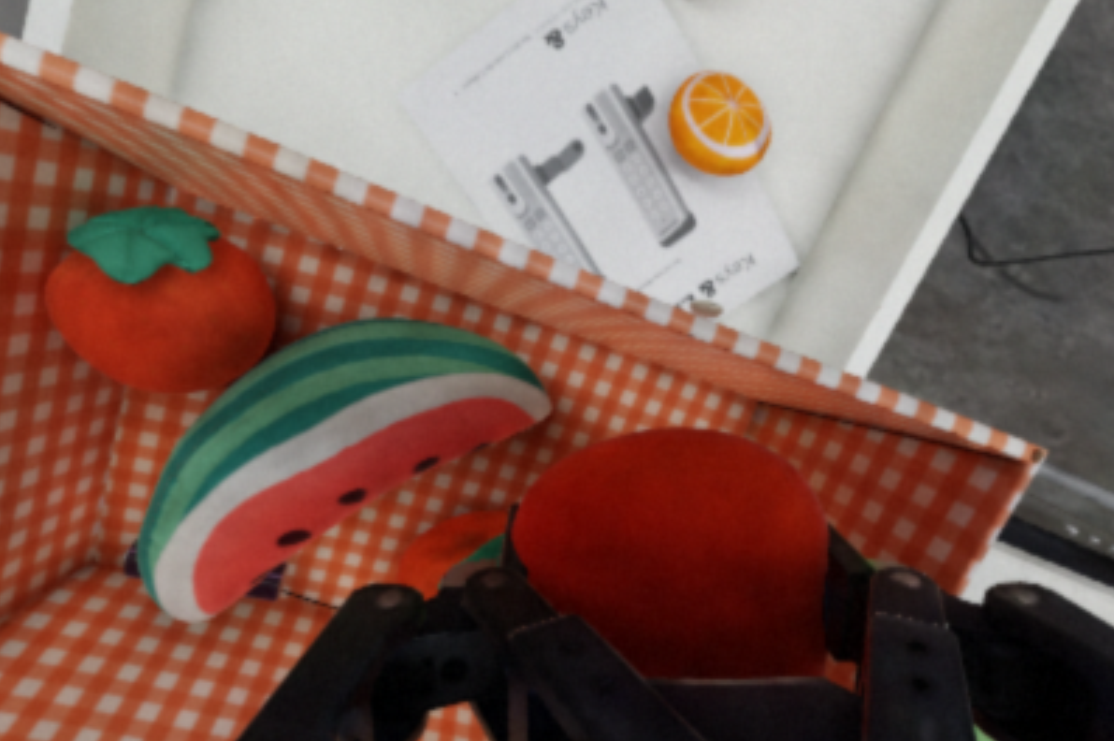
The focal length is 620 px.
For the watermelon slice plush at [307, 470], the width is 5.1 centimetres.
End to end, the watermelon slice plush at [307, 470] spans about 11.6 centimetres.
